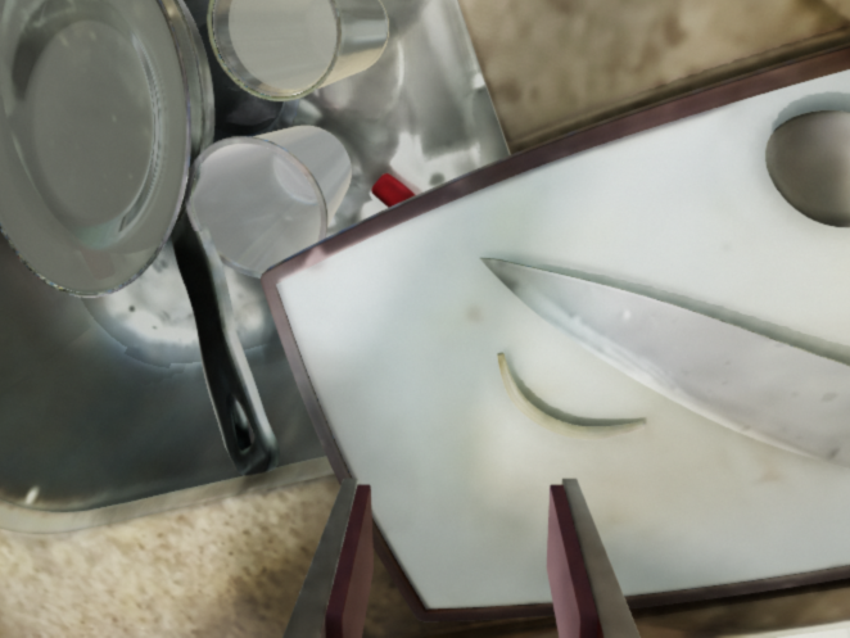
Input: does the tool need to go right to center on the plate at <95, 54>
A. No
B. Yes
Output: A. No
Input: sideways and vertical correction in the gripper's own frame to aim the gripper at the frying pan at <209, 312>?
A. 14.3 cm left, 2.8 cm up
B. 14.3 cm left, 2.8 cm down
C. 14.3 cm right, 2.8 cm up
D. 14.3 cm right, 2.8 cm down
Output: B. 14.3 cm left, 2.8 cm down
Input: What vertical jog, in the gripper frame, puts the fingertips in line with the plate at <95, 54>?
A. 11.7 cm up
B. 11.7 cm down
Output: A. 11.7 cm up
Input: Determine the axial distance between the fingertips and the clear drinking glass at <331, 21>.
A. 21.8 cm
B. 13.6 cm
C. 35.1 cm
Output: A. 21.8 cm
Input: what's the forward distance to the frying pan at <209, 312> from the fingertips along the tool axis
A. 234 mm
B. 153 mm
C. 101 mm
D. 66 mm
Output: A. 234 mm
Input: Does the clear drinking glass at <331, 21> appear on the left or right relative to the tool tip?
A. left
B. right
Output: A. left
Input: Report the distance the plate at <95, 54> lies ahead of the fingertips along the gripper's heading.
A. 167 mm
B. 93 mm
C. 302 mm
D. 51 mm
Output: C. 302 mm
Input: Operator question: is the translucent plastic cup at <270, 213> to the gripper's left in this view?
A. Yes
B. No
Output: A. Yes
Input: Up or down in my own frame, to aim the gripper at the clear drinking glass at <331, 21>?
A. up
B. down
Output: A. up
